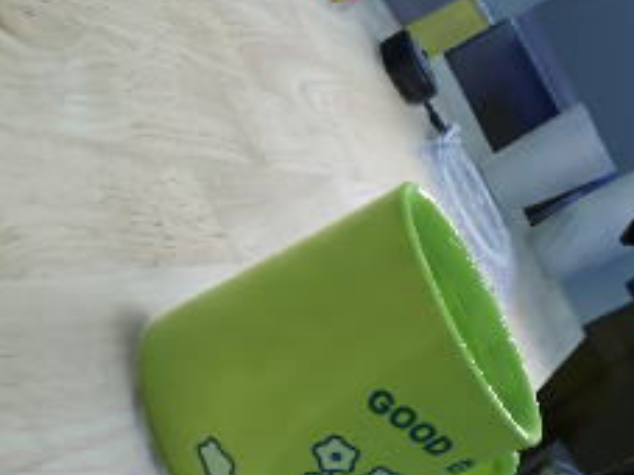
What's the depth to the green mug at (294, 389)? 31.8 centimeters or so.
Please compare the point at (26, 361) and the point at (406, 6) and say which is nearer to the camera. The point at (26, 361), it seems.
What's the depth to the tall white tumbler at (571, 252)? 142.0 centimeters.
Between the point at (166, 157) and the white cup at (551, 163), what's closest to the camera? The point at (166, 157), by the look of it.
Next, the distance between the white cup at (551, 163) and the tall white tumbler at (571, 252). Around 15.5 centimeters.
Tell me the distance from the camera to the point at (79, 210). The depth is 36.5 centimeters.
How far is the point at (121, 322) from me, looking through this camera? Depth: 35.5 centimeters.
